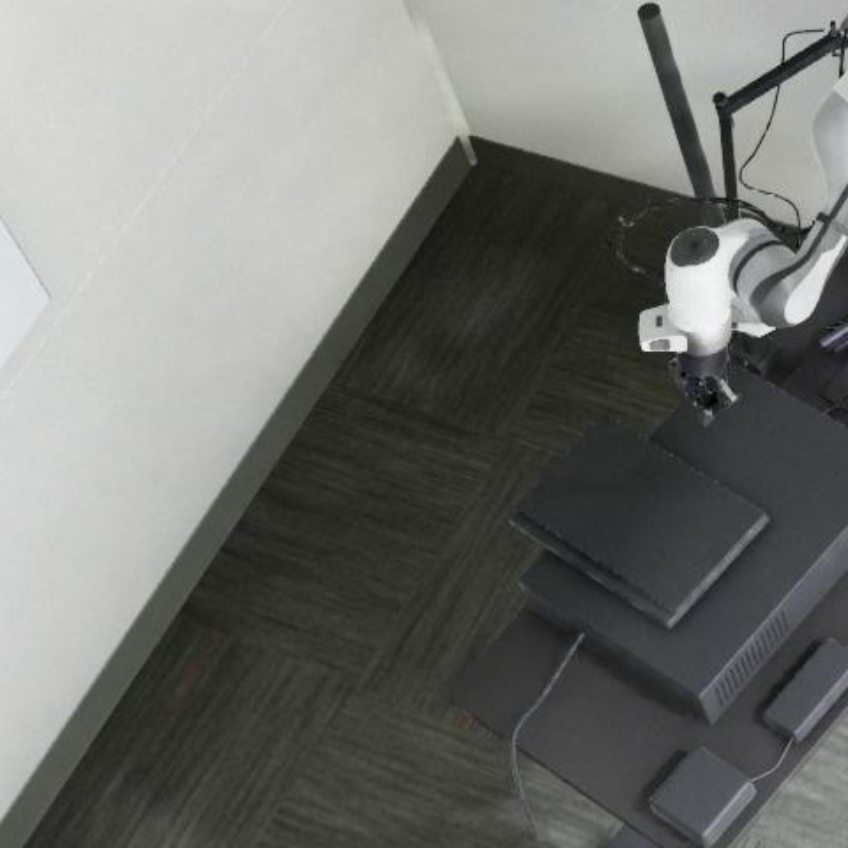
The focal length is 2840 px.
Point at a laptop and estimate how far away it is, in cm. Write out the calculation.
Pixel: (626, 488)
Opposite edges: (597, 581), (678, 459)
Span in pixels = √((678 - 597)² + (581 - 459)²) = 146 px
True span ≈ 23.5 cm
Distance from the camera = focal length × true span / span in pixels = 2840 × 23.5 / 146 = 457.1 cm
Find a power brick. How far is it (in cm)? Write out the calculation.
Pixel: (785, 716)
Opposite edges: (778, 731), (847, 650)
Span in pixels = √((847 - 778)² + (731 - 650)²) = 106 px
True span ≈ 16.0 cm
Distance from the camera = focal length × true span / span in pixels = 2840 × 16.0 / 106 = 428.7 cm
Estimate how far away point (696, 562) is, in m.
4.263
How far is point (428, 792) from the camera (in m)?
5.300
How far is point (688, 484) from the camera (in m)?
4.349
